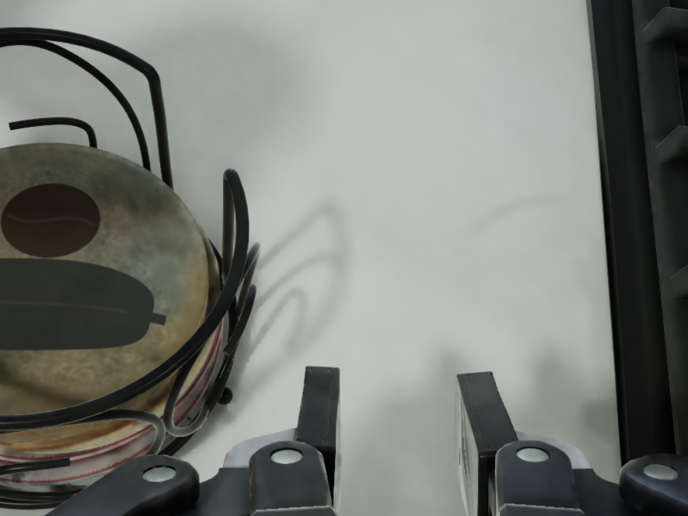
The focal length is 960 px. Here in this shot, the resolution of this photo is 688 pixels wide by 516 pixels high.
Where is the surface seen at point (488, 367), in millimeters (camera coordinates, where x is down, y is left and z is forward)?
(37, -49, 325)

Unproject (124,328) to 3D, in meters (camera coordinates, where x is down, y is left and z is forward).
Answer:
(0.020, 0.063, 0.276)

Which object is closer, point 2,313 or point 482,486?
point 482,486

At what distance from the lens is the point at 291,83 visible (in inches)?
15.00

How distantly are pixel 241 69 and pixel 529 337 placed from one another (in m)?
0.15

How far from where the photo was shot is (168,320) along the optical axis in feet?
0.92

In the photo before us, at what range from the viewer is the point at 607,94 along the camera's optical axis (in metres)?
0.39

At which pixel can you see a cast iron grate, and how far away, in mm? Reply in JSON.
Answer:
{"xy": [655, 22], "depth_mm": 382}

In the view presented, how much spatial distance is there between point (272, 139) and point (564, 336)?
0.13 meters

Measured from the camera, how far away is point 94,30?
38.4 cm

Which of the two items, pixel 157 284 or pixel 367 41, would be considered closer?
pixel 157 284

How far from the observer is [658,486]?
0.14 metres

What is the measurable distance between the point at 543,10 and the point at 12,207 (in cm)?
24.4

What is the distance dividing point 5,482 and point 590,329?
197 mm

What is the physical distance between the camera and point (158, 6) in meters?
0.40

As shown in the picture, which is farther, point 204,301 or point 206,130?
point 206,130

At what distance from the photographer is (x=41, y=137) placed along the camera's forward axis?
35.5 centimetres

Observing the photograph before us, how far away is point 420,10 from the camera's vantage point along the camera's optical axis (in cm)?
41.0
